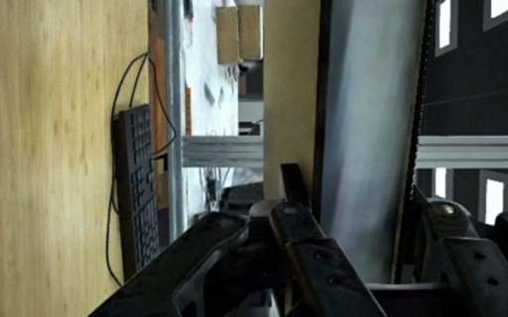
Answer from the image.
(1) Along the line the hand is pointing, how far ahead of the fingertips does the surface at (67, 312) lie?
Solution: About 0.232 meters, forward only.
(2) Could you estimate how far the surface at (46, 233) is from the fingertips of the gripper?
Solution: Something like 0.368 meters.
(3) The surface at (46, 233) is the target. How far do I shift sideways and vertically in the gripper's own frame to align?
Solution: Go 0.242 meters left and 0.160 meters down.
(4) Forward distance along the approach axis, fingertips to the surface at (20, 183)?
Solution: 0.206 meters.
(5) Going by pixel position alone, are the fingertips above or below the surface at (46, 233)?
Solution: The fingertips appear above the surface at (46, 233) in the picture.
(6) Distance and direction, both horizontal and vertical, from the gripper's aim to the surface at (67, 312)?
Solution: 0.238 meters left and 0.264 meters down.
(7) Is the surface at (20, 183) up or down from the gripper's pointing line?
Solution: Shift down.
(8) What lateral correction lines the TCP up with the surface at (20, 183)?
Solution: Around 0.245 meters left.
